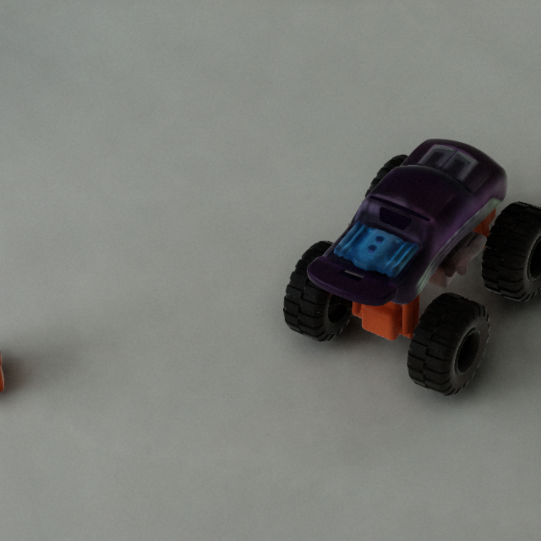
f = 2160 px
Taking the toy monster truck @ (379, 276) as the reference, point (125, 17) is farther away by 6 inches.
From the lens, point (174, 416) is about 23 inches away.
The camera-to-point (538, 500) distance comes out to 22 inches.
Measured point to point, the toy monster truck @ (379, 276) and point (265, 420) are 2 inches apart.
